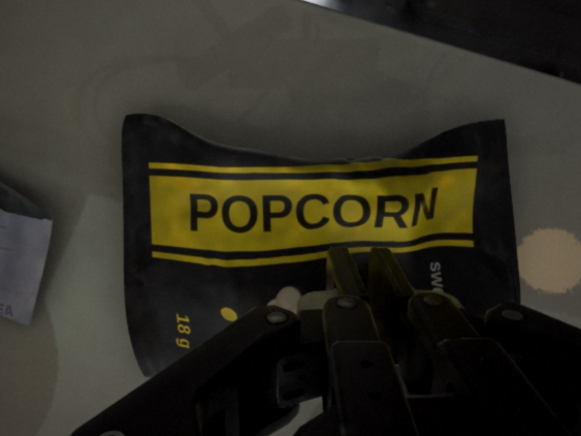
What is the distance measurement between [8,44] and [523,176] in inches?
9.26

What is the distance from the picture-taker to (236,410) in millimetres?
106

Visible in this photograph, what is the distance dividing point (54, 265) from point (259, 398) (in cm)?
16.0

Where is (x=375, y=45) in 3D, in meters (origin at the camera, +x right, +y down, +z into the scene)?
(0.036, -0.074, 0.215)

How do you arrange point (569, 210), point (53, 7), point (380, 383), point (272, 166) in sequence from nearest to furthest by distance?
point (380, 383)
point (272, 166)
point (53, 7)
point (569, 210)

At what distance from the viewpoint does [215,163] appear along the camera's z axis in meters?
0.183

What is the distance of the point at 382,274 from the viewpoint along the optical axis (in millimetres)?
151

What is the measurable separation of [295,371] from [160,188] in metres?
0.104

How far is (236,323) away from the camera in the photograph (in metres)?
0.117

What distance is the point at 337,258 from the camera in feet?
0.516

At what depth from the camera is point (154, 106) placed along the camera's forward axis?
0.220 m

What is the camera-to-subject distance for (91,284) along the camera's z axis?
9.56 inches

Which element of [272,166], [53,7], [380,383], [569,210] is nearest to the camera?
[380,383]

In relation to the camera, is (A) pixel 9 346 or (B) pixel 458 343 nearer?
(B) pixel 458 343

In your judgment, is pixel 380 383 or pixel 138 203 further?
pixel 138 203

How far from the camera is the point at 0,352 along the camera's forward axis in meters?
0.252

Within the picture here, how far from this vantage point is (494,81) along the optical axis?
0.724ft

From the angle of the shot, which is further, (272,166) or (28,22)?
(28,22)

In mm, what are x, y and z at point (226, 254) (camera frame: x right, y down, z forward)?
(-24, 14, 187)

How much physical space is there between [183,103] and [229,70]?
2.5cm

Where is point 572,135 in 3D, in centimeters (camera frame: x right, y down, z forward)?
(12.8, -3.7, 22.9)

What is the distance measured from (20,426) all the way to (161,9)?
0.734 ft

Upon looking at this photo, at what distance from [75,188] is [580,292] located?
249 millimetres
